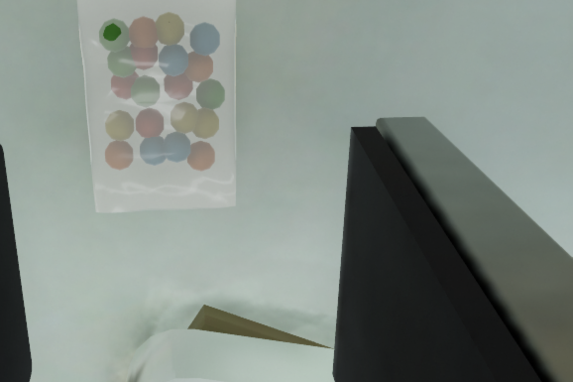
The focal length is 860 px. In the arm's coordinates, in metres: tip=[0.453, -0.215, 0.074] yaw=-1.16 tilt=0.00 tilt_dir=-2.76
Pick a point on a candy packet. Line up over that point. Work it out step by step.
Candy packet: pixel (179, 5)
Spot straight below the gripper: (174, 127)
Gap right in the image ≈ 0.002 m
Gap up in the image ≈ 0.014 m
Image right, in the arm's axes = (cos(yaw), sin(yaw)) = (cos(-1.16), sin(-1.16)) = (0.399, -0.917)
Image up, in the arm's axes = (-sin(yaw), cos(yaw)) = (0.917, 0.399)
Move = gap right * image right + gap up * image up = 0.002 * (0.399, -0.917) + 0.014 * (0.917, 0.399) = (0.014, 0.004) m
Target = tip + move = (0.453, -0.215) + (0.014, 0.004) = (0.467, -0.211) m
Length of the move = sqrt(0.014^2 + 0.004^2) = 0.015 m
Lined up already (within 0.02 m)? 0.015 < 0.02, so yes
